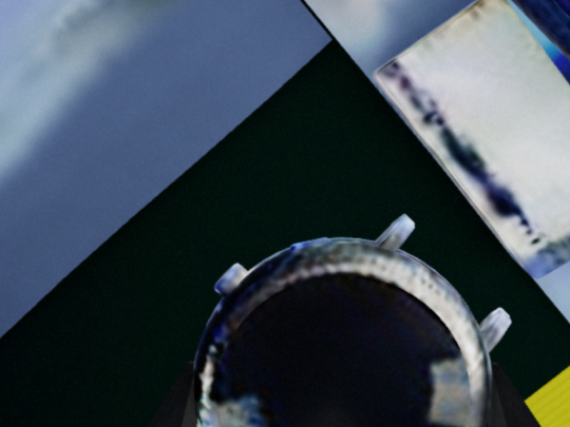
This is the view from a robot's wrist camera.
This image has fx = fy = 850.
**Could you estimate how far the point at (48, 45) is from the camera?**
approx. 20.6 centimetres

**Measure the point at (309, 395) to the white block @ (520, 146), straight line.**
approx. 8.2 centimetres

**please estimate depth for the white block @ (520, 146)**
approx. 17.9 centimetres

